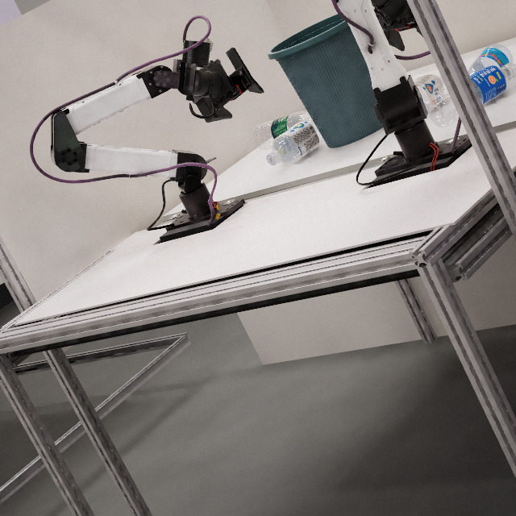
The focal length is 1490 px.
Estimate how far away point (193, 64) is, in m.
3.146
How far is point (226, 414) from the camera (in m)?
4.424
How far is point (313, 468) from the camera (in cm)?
374.8
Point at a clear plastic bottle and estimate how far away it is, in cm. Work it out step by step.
Location: (301, 145)
Edges: (287, 129), (305, 154)
Size in pixels = √((305 - 287)² + (154 - 129)²) = 31 px
Actual size ≈ 7.0 cm
Distance = focal length × actual size / size in pixels = 1490 × 7.0 / 31 = 336.5 cm
